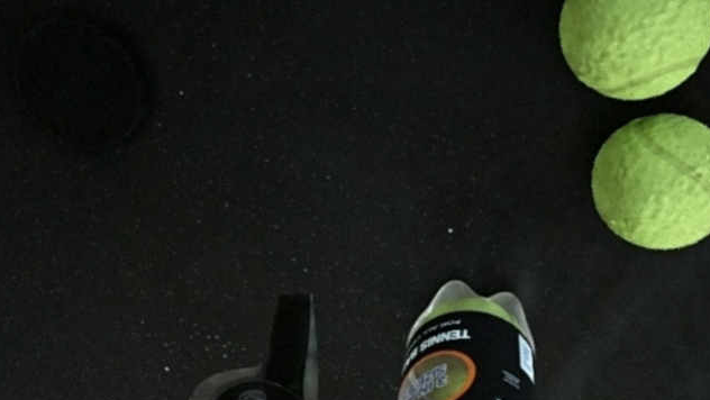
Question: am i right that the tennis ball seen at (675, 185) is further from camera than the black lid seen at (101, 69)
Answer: No

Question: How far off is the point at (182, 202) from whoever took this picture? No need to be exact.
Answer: 48 centimetres

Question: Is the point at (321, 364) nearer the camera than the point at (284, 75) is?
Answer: No

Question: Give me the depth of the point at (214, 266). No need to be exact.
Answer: 49 centimetres

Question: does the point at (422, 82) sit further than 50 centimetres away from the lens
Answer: No

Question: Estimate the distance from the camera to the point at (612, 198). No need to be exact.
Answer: 37 centimetres

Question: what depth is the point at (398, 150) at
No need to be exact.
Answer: 44 centimetres

